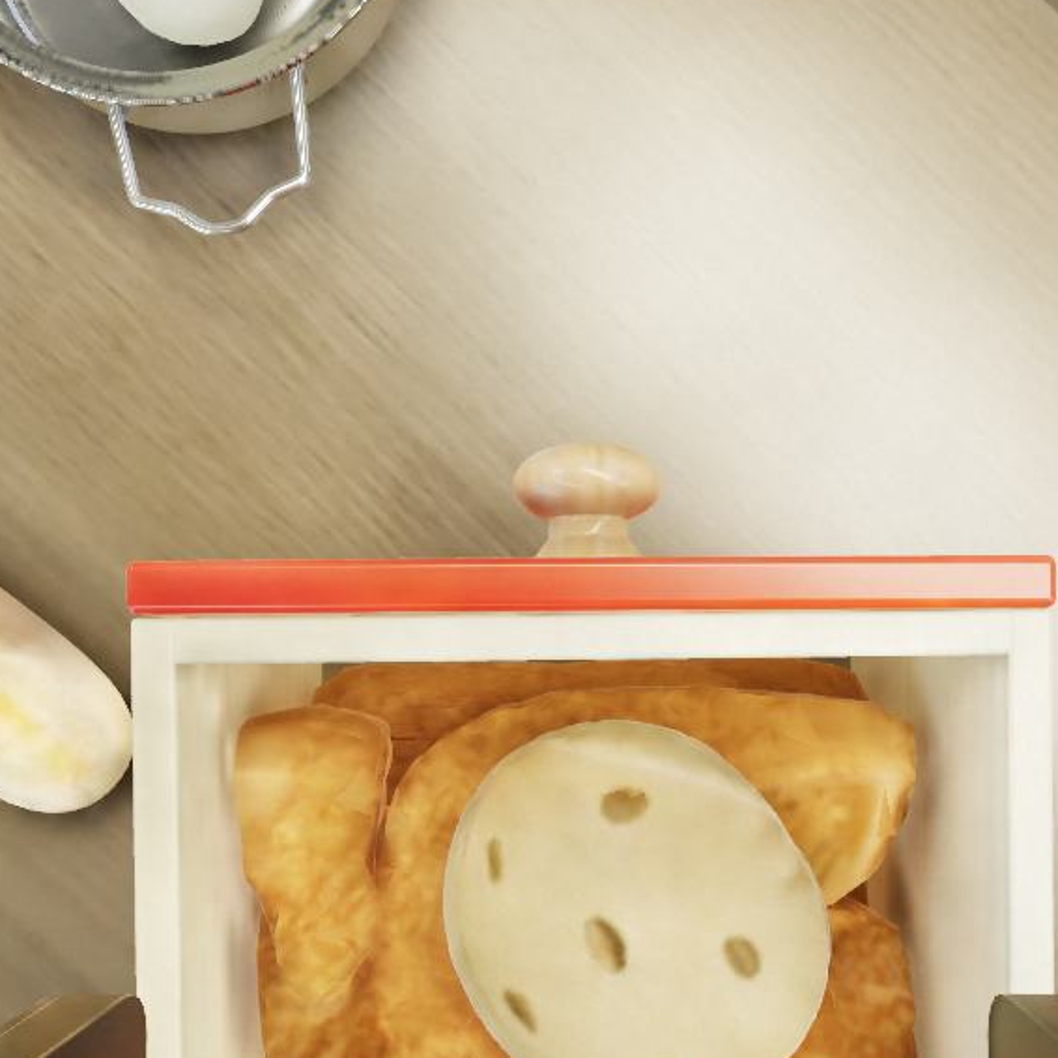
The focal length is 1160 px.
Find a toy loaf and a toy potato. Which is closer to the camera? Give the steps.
Toy loaf: pixel (23, 724), depth ≈ 21.8 cm
Toy potato: pixel (630, 892), depth ≈ 14.5 cm
Comparison: 14.5 < 21.8
Closer: toy potato
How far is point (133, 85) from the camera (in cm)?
20.8
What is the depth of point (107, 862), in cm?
24.1
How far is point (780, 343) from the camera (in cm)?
24.0
